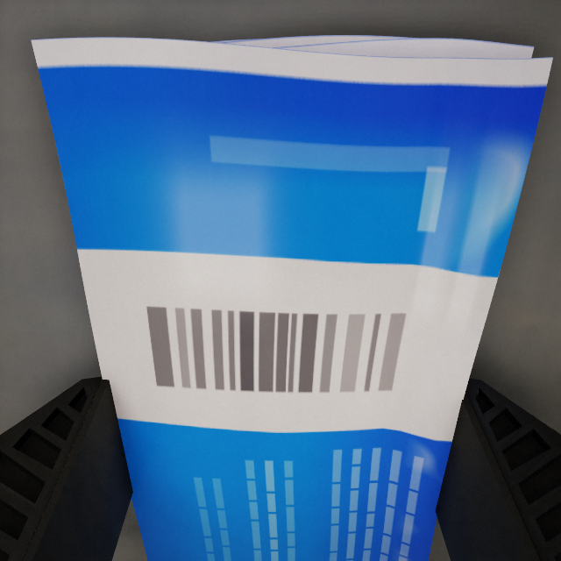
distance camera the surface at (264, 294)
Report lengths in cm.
About 7.2 centimetres.
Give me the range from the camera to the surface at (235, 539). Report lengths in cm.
About 10.1 centimetres.
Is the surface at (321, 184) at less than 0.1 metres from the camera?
Yes.
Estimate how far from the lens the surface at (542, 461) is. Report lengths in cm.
About 6.9 centimetres.
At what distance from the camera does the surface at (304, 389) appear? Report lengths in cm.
About 8.1 centimetres.
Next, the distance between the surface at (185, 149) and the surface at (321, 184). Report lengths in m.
About 0.017 metres.
